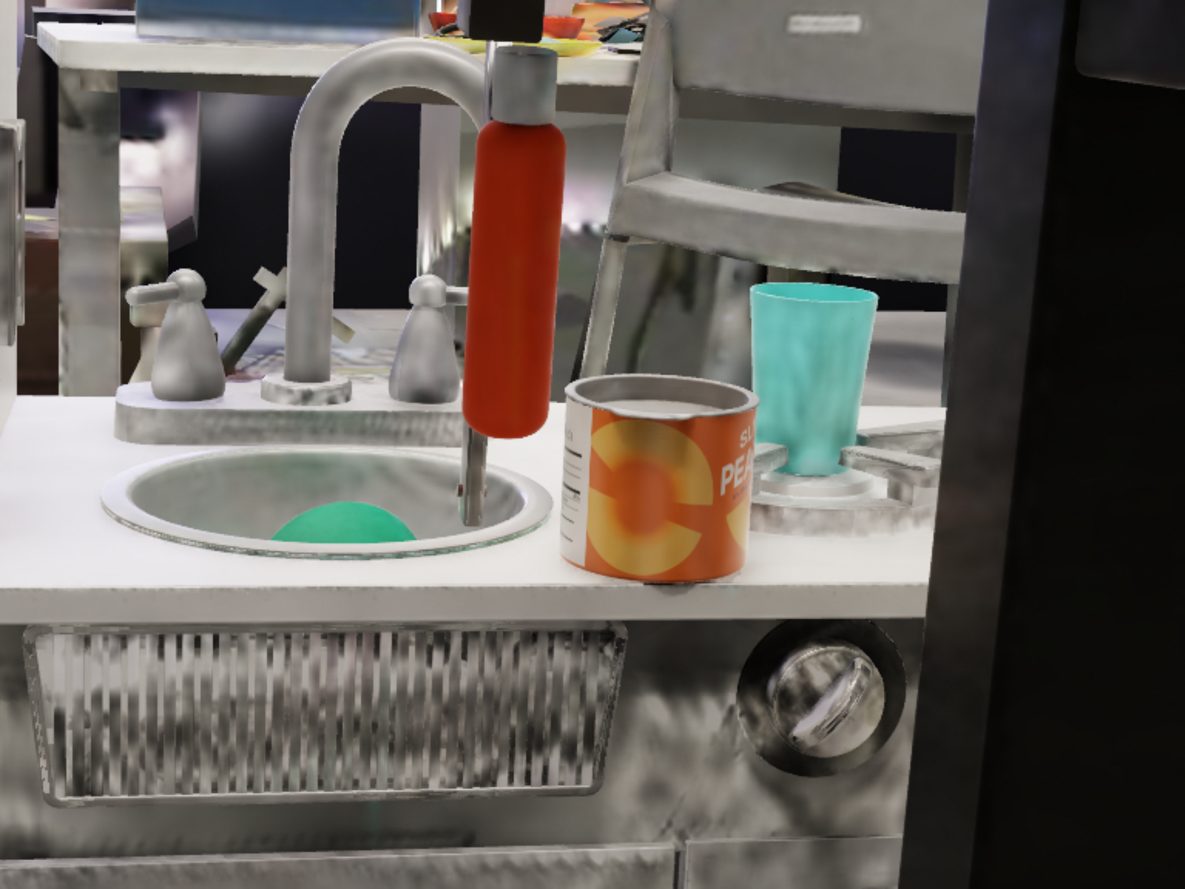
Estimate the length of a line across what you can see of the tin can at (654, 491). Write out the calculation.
Actual span ≈ 6.3 cm
Opposite edges: (561, 487), (751, 497)
Apparent span = √((751 - 561)² + (497 - 487)²) = 190 px
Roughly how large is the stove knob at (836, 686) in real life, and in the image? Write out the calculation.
Actual span ≈ 4.0 cm
Opposite edges: (783, 739), (867, 656)
Apparent span = √((867 - 783)² + (739 - 656)²) = 118 px
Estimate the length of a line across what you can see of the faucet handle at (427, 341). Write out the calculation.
Actual span ≈ 5.5 cm
Opposite edges: (422, 404), (433, 275)
Apparent span = √((433 - 422)² + (404 - 275)²) = 129 px
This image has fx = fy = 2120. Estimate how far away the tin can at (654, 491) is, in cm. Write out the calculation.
Depth = focal length · actual span / apparent span = 2120 · 6.3 / 190 = 70.3 cm
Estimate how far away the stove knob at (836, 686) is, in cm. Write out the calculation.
Depth = focal length · actual span / apparent span = 2120 · 4.0 / 118 = 71.9 cm
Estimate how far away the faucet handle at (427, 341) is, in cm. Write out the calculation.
Depth = focal length · actual span / apparent span = 2120 · 5.5 / 129 = 90.4 cm
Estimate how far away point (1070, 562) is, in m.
0.456
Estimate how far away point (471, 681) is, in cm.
69.5
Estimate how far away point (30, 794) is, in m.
0.683
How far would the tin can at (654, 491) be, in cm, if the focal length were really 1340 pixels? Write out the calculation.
Depth = focal length · actual span / apparent span = 1340 · 6.3 / 190 = 44.4 cm
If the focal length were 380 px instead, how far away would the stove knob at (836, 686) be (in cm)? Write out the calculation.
Depth = focal length · actual span / apparent span = 380 · 4.0 / 118 = 12.9 cm
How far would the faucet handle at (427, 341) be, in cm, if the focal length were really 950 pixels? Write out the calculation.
Depth = focal length · actual span / apparent span = 950 · 5.5 / 129 = 40.5 cm
